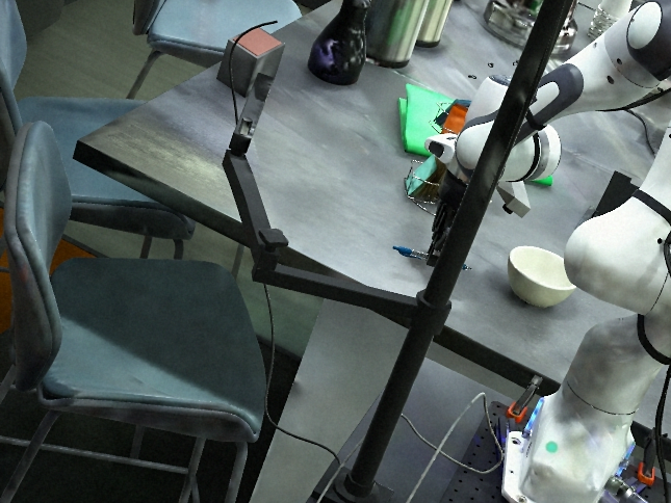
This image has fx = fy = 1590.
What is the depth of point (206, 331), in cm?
305.2
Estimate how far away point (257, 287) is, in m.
4.41
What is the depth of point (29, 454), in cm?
277.3
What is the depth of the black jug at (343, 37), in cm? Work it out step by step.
Physical span ≈ 9.5 cm
Opposite edges: (322, 31), (366, 45)
Span in the image = √((366 - 322)² + (45 - 31)²) = 46 px
Depth = focal length · physical span / span in the image = 1590 · 9.5 / 46 = 328.4 cm
